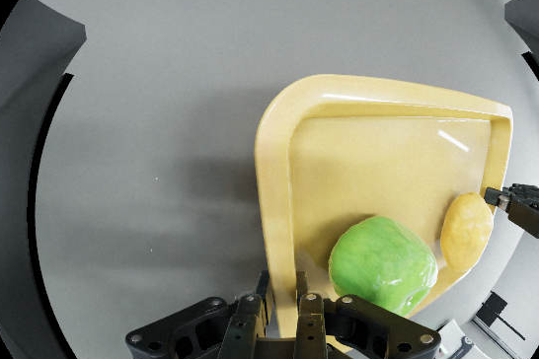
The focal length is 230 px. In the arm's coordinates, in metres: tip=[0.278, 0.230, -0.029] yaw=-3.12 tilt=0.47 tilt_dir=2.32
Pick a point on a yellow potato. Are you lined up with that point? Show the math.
Yellow potato: pixel (464, 223)
Where the gripper would land: (268, 245)
Gap right in the image ≈ 0.179 m
Gap up in the image ≈ 0.011 m
Image right, in the arm's axes = (cos(yaw), sin(yaw)) = (cos(-3.12), sin(-3.12)) = (-1.000, -0.022)
Image up, in the arm's axes = (-sin(yaw), cos(yaw)) = (0.022, -1.000)
Move = gap right × image right + gap up × image up = 0.179 × (-1.000, -0.022) + 0.011 × (0.022, -1.000) = (-0.179, -0.015) m
Target = tip + move = (0.278, 0.230) + (-0.179, -0.015) = (0.099, 0.215) m
Length of the move = √((-0.179)² + (-0.015)²) = 0.180 m
Lined up (within 0.02 m)? 0.180 ≥ 0.02, so no
